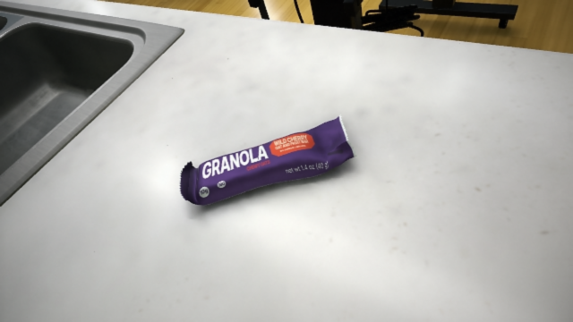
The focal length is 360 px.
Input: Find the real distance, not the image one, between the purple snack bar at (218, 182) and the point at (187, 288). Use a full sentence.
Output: The estimated distance from the point at (187, 288) to the purple snack bar at (218, 182) is 8.0 centimetres.
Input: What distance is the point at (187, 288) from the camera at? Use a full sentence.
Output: The distance from the camera to the point at (187, 288) is 25.7 centimetres.
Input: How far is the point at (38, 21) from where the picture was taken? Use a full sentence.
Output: From the lens, the point at (38, 21) is about 65.3 centimetres away.
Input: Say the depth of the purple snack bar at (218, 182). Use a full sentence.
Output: The camera depth at the purple snack bar at (218, 182) is 28.7 centimetres.
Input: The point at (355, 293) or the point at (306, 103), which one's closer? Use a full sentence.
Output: Of the two, the point at (306, 103) and the point at (355, 293), the one nearest the camera is the point at (355, 293).
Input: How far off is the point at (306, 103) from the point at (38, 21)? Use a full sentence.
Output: The real-world distance between the point at (38, 21) and the point at (306, 103) is approximately 58.9 centimetres.
